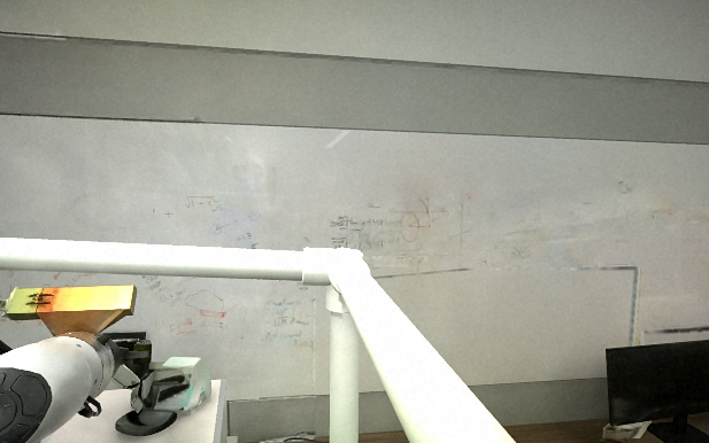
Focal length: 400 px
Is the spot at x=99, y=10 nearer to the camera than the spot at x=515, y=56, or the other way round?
the spot at x=99, y=10
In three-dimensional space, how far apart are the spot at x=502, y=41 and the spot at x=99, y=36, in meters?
roughly 1.71 m
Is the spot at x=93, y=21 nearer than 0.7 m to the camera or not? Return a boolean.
false
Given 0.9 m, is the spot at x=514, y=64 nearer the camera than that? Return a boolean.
false
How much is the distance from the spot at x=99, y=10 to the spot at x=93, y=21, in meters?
roughly 0.05 m
